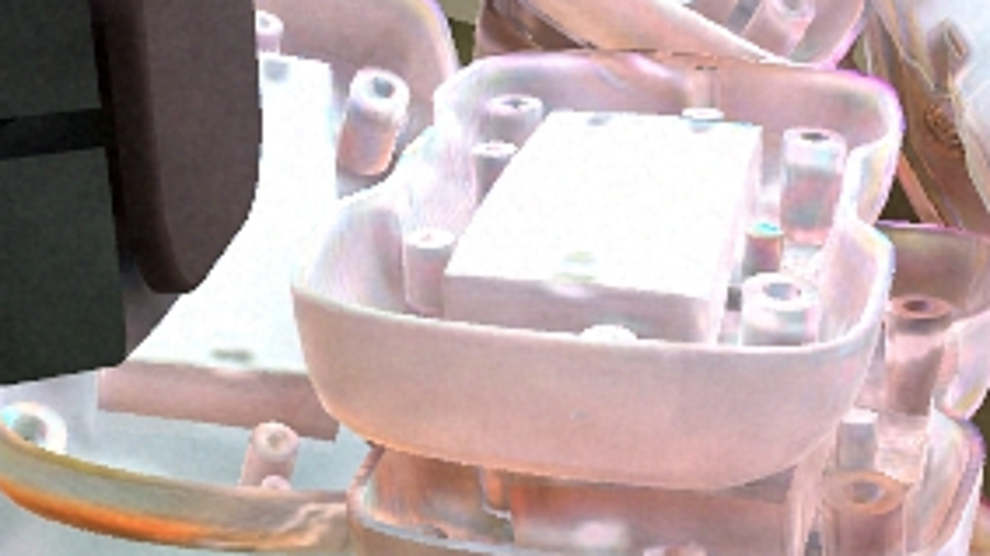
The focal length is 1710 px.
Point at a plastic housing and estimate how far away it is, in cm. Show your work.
Pixel: (589, 330)
Edges: (304, 240), (891, 288)
Apparent size = √((891 − 304)² + (288 − 240)²) = 589 px
Real size ≈ 5.7 cm
Depth = focal length × real size / apparent size = 1710 × 5.7 / 589 = 16.5 cm
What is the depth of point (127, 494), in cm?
16.6
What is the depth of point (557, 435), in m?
0.150
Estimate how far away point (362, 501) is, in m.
0.152
